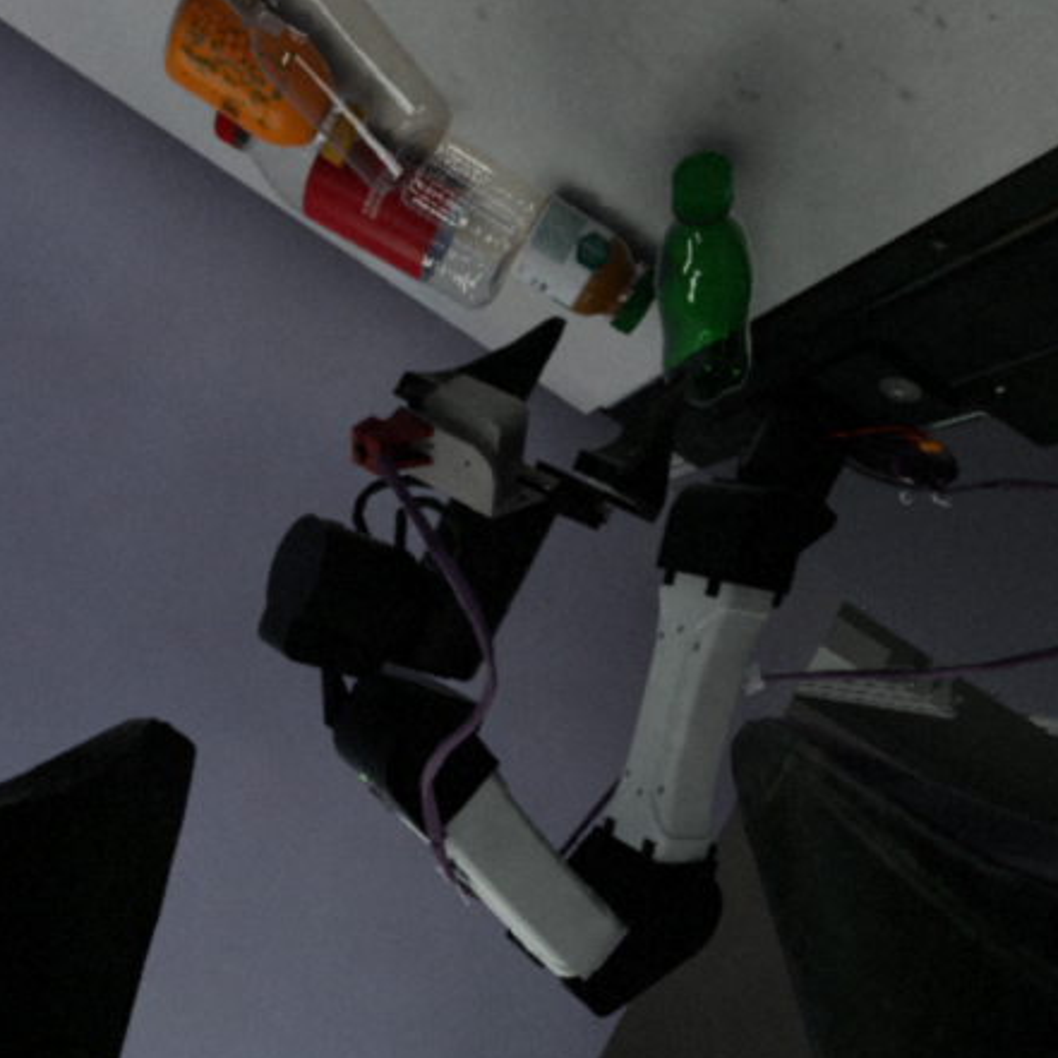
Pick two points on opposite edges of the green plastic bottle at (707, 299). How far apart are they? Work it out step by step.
True span ≈ 5.5 cm
Edges: (654, 299), (753, 299)
Span in the image = 753 - 654 = 99 px
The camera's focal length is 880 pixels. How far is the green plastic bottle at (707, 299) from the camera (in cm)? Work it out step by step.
Distance = focal length × true span / span in the image = 880 × 5.5 / 99 = 48.9 cm
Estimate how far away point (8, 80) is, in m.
0.795
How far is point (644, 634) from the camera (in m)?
0.920
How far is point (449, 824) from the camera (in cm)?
48.6
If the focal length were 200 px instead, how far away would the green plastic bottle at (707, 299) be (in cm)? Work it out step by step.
Distance = focal length × true span / span in the image = 200 × 5.5 / 99 = 11.1 cm
